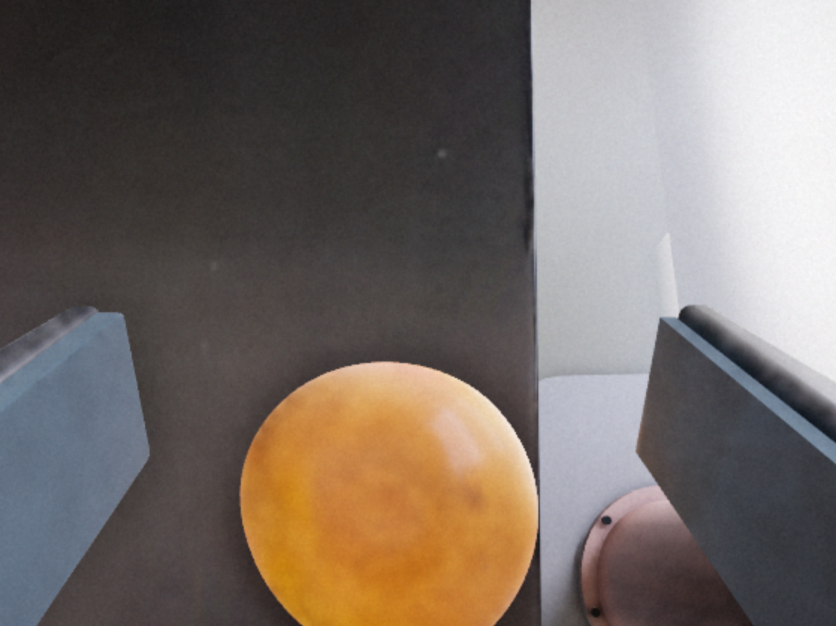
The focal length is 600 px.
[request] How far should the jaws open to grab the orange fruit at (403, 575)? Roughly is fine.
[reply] 4 centimeters
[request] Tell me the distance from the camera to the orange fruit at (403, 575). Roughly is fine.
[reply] 8 centimeters
